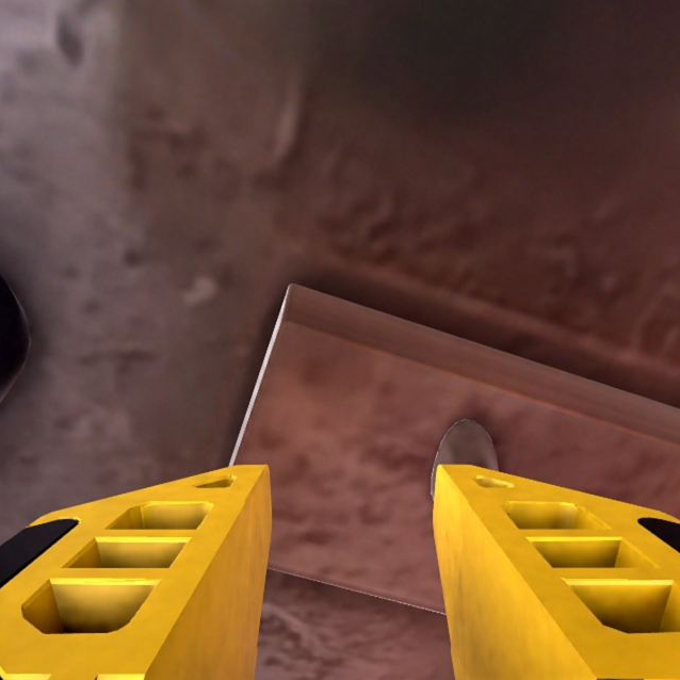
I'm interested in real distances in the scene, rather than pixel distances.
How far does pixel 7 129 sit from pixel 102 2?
0.04 metres

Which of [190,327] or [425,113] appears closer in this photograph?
[425,113]

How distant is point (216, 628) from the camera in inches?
2.86

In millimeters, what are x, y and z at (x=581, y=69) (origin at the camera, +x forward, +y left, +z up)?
(167, -63, 70)

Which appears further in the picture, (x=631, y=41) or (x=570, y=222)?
(x=570, y=222)

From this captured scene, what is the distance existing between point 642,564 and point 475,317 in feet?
0.42

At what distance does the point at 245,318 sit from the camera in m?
0.20

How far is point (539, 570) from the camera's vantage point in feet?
0.22

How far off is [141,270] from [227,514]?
0.12 meters

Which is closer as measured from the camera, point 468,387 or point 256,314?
point 468,387

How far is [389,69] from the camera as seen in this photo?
0.17 metres

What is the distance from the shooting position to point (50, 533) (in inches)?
3.03

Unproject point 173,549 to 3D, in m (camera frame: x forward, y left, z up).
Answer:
(0.076, 0.020, -0.025)

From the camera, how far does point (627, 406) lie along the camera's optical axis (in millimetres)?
194

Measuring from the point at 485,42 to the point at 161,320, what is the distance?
0.392 ft

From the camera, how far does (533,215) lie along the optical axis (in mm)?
183

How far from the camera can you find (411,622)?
0.25 metres

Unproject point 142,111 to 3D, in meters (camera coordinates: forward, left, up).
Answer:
(0.171, 0.052, 0.061)

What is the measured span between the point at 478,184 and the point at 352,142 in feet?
0.12

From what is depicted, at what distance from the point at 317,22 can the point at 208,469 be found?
142 millimetres

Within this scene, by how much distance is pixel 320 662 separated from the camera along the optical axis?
0.26m
